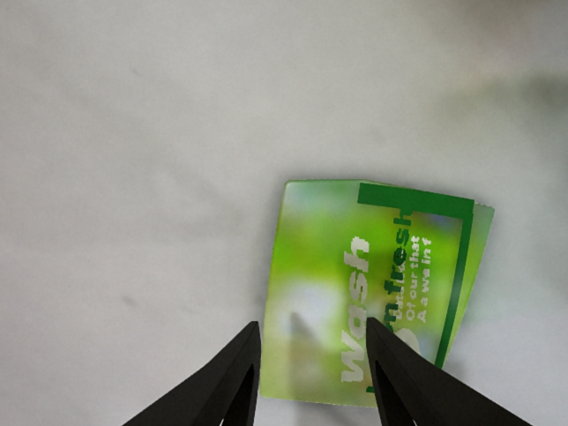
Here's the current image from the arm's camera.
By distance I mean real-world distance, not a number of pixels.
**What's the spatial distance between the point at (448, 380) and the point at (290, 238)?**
About 10.2 cm.

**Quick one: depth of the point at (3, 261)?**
About 18.4 cm.

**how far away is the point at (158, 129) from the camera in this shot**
About 16.2 cm.

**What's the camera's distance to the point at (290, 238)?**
About 15.2 cm.

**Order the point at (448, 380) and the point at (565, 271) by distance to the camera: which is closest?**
The point at (448, 380).

